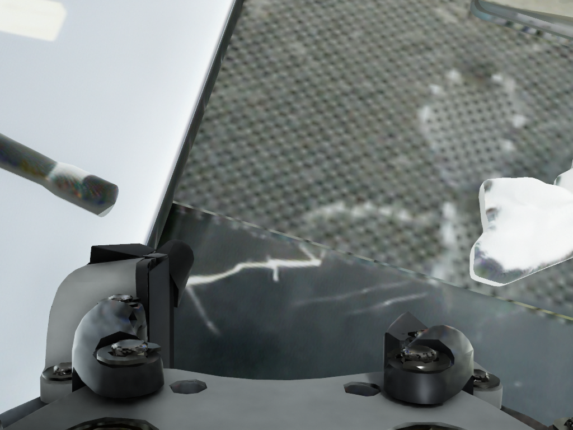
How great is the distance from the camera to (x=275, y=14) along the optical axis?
302 mm

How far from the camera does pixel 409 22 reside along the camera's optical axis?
0.305 metres

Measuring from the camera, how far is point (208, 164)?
0.856 ft

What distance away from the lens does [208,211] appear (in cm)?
25.2

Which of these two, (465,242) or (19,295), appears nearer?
(19,295)

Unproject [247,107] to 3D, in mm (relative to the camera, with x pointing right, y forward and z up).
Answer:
(-21, 276, 58)

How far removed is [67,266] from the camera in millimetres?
211

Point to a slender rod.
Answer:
[79, 180]

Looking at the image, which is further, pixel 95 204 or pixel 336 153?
pixel 336 153

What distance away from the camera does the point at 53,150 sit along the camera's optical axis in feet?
0.758

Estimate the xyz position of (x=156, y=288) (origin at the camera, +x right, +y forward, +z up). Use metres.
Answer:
(-0.032, 0.126, -0.018)

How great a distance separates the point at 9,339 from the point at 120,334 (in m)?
0.148

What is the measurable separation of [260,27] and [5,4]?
132mm

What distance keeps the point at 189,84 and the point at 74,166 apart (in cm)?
7.0

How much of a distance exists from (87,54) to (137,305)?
189 millimetres

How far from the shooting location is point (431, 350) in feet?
0.245

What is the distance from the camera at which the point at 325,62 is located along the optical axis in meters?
0.290

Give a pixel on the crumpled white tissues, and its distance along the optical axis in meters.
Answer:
(519, 237), 0.227 meters

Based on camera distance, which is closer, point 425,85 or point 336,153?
point 336,153
